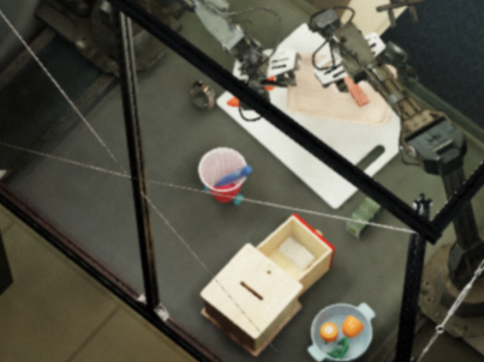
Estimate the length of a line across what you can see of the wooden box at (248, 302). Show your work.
True size: about 18.3 cm
Edge pixels: (222, 331), (280, 267)
Apparent size = sqrt((280 - 222)^2 + (331 - 267)^2) = 86 px
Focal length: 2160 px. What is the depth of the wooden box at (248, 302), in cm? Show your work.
Depth = focal length * true size / apparent size = 2160 * 18.3 / 86 = 459.6 cm
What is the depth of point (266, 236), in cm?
446.5
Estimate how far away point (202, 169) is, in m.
4.423
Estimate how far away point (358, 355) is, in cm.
429.6
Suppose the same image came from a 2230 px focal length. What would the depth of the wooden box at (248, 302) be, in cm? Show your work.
Depth = focal length * true size / apparent size = 2230 * 18.3 / 86 = 474.5 cm
